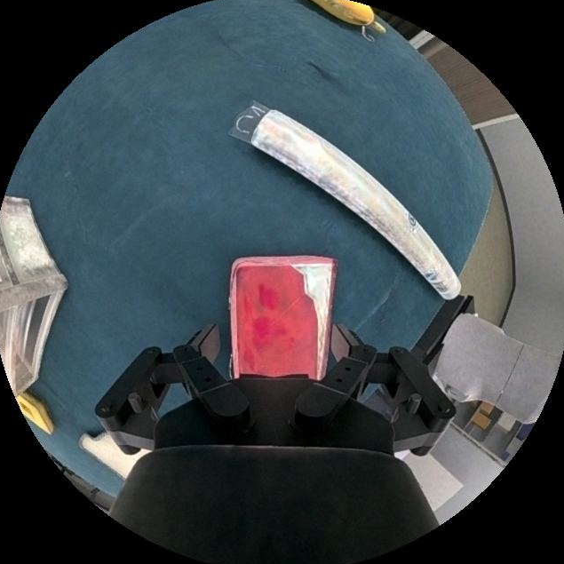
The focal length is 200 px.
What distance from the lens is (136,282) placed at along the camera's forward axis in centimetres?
14.0

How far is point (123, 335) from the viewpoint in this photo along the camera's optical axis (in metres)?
0.142

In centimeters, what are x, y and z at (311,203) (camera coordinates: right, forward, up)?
(2.6, 16.5, 6.9)

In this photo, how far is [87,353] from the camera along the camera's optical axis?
13.2 centimetres

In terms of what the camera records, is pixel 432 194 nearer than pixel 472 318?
Yes

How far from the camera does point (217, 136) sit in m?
0.135

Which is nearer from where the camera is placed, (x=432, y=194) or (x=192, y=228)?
(x=192, y=228)

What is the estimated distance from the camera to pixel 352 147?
16.5 cm

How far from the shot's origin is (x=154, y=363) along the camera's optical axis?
0.082 meters

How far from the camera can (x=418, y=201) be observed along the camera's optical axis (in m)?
0.197

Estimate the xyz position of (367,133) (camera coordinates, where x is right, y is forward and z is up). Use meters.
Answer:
(0.095, 0.166, 0.165)

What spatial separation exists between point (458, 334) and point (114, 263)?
0.461 meters

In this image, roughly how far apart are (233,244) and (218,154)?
0.265 ft

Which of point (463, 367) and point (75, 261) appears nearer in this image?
point (75, 261)

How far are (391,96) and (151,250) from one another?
35.3 centimetres

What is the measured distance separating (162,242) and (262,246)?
8.4 cm

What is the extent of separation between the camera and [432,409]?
48mm
